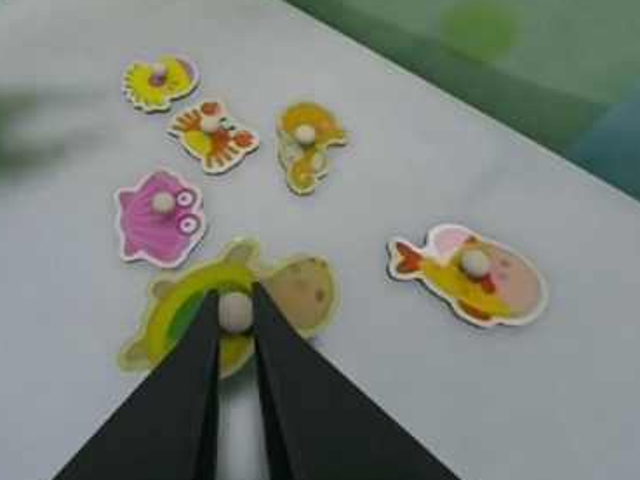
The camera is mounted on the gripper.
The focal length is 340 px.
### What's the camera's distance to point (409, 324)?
Somewhere near 0.186 m.

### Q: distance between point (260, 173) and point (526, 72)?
Best guess: 0.193 m.

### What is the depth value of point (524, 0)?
Looks like 0.223 m.

